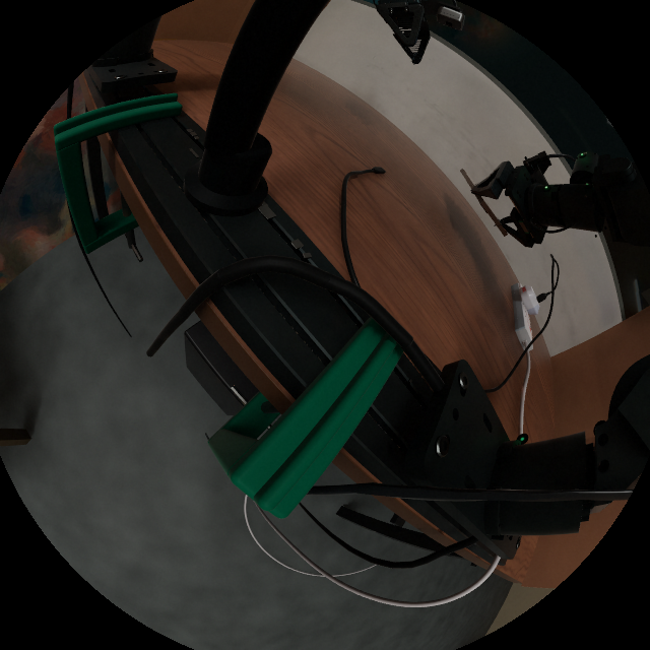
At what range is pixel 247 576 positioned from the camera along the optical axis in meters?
0.493

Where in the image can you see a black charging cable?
(343, 224)

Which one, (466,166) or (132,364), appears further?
(132,364)

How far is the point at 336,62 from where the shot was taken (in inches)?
19.50

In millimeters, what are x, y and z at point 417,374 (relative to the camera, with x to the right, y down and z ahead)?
(55, 29, 135)

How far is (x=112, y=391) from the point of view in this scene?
541 mm

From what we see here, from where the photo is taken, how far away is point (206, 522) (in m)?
0.537

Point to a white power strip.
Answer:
[520,319]

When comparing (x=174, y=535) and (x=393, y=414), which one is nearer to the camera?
(x=393, y=414)

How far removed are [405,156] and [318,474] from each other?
0.556 m

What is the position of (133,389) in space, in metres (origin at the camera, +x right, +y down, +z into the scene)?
(-0.617, 0.208, 0.587)

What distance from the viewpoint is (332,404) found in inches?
3.39

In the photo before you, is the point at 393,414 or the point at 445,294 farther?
the point at 445,294

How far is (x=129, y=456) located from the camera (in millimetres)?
499

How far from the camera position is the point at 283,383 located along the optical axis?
0.354 ft

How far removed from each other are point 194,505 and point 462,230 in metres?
1.042

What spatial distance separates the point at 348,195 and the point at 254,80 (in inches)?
6.61

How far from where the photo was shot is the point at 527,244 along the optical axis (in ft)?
0.856

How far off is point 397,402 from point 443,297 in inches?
6.12
